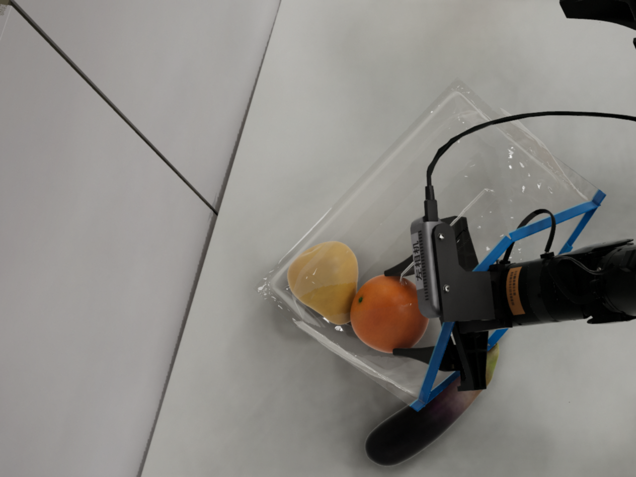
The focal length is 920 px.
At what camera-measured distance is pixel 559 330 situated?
0.94m

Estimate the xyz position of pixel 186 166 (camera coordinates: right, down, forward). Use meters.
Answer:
(-0.133, -0.072, 0.921)

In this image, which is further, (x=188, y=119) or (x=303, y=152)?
(x=303, y=152)

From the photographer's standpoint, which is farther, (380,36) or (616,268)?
(380,36)

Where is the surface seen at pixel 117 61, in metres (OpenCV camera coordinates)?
(-0.159, -0.140, 0.727)

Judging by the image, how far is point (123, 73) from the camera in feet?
2.43

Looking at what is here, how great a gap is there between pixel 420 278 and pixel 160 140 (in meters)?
0.27

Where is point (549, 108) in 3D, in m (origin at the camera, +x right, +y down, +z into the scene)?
(0.253, -0.142, 1.002)

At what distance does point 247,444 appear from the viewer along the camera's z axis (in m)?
0.96

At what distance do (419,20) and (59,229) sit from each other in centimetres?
52.8

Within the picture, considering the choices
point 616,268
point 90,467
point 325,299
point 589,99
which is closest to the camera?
point 616,268

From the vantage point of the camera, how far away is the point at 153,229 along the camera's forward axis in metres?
0.87

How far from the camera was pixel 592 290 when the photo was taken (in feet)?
2.41

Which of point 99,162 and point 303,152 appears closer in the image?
point 99,162

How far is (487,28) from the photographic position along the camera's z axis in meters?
1.03

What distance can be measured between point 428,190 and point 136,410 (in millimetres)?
375

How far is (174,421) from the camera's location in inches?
38.38

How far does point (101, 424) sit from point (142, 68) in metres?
0.33

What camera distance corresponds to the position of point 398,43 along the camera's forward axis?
1042 millimetres

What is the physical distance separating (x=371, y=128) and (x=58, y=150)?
437 mm

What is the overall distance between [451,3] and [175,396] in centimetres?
53.6

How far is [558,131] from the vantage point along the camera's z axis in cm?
99.4

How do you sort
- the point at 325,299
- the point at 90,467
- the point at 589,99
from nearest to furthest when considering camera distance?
the point at 90,467 < the point at 325,299 < the point at 589,99
